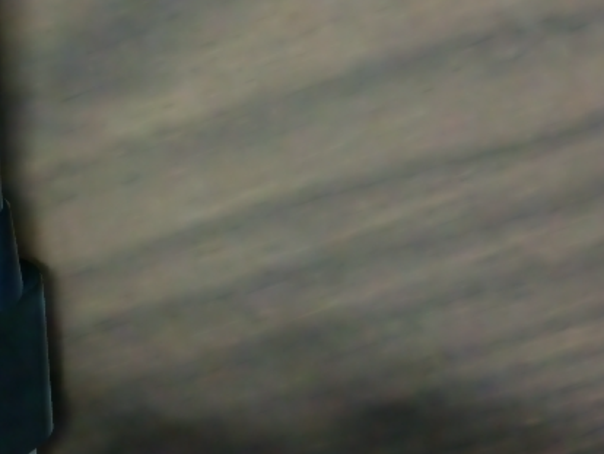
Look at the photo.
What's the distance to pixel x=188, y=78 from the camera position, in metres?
roughly 0.144 m

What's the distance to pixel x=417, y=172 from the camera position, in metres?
roughly 0.154 m

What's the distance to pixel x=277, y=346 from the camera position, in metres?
roughly 0.166 m

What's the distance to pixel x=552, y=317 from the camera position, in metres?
roughly 0.167 m

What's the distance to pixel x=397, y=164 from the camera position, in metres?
roughly 0.153 m

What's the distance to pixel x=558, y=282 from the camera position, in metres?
roughly 0.164 m

